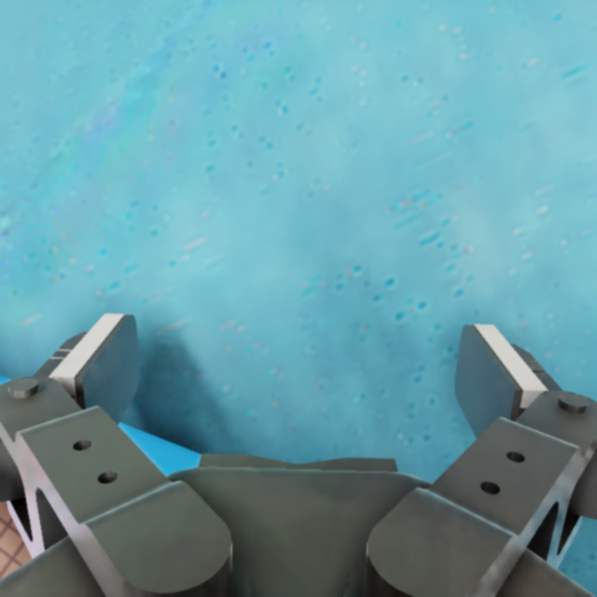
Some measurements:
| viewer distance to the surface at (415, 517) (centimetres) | 6.4 |
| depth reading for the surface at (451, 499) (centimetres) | 7.0 |
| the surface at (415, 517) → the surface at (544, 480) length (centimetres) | 2.2 |
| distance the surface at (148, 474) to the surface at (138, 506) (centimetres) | 0.9 |
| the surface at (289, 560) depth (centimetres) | 6.8 |
